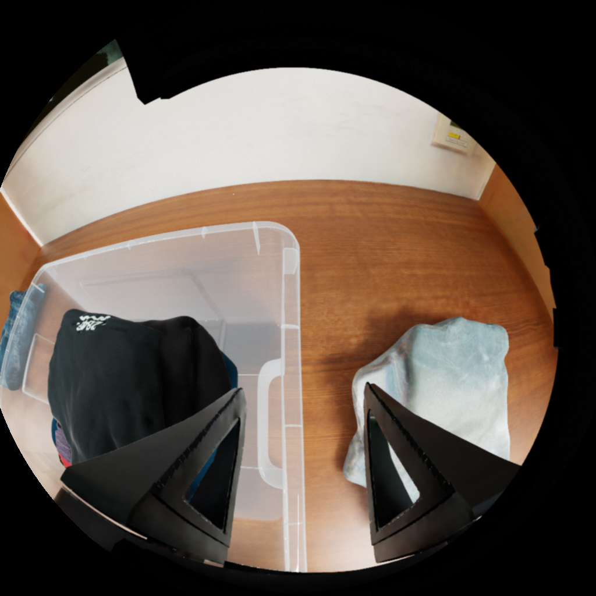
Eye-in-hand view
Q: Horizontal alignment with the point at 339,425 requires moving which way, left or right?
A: right
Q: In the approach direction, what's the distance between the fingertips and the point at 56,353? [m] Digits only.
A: 0.028
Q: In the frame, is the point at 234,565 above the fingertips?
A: no
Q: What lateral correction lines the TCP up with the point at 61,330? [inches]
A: 10.2 left
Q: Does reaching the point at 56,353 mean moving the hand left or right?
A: left
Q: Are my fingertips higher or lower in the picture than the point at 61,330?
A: lower
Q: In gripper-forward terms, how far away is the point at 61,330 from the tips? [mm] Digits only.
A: 46
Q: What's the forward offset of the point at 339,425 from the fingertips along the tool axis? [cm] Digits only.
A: 7.9
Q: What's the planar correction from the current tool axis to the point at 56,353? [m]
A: 0.263 left and 0.023 down
